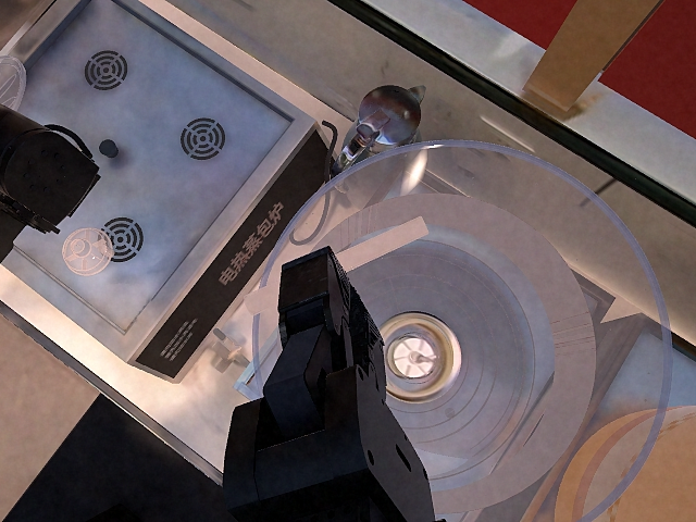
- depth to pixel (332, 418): 20.7 cm
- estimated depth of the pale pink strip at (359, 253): 34.9 cm
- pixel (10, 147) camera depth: 52.9 cm
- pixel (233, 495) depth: 20.5 cm
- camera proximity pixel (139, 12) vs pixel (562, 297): pixel (562, 297)
